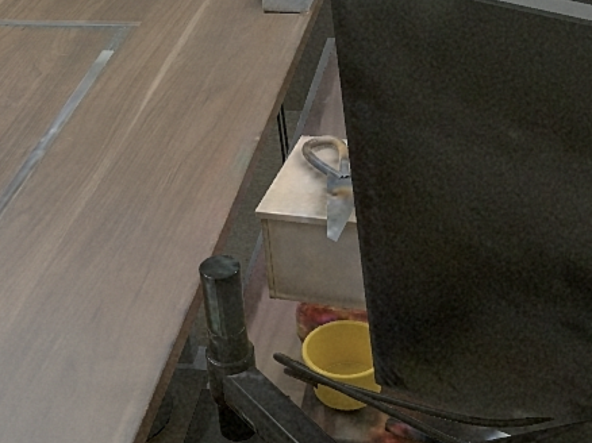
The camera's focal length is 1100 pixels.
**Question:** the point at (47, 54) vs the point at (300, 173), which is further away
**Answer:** point at (47, 54)

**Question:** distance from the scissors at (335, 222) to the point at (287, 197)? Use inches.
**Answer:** 3.0

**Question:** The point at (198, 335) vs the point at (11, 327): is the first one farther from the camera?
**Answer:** Yes

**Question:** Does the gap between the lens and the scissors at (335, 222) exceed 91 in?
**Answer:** No

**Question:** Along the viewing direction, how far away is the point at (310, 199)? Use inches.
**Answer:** 42.3

